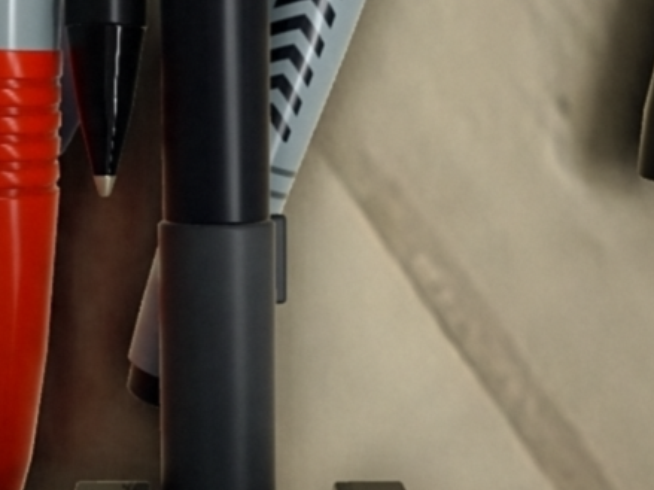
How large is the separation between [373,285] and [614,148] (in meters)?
0.030

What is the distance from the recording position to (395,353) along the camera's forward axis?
0.132m

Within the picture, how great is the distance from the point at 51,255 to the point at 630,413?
69 millimetres

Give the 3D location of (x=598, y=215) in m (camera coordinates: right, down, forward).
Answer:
(0.030, -0.003, 0.132)

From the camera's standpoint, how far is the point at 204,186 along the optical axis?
0.341 feet

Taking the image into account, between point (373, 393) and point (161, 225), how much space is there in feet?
0.125

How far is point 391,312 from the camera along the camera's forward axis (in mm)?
131

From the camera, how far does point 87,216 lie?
125 millimetres

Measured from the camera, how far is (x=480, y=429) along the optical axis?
13.5 cm

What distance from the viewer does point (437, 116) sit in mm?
128

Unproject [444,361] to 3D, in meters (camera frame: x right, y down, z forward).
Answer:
(0.013, 0.013, 0.133)

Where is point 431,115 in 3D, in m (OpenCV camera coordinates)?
(0.011, -0.014, 0.128)

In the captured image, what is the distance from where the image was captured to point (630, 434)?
13.7 cm

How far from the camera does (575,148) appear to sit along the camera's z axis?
13.1cm

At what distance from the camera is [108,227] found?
126 millimetres
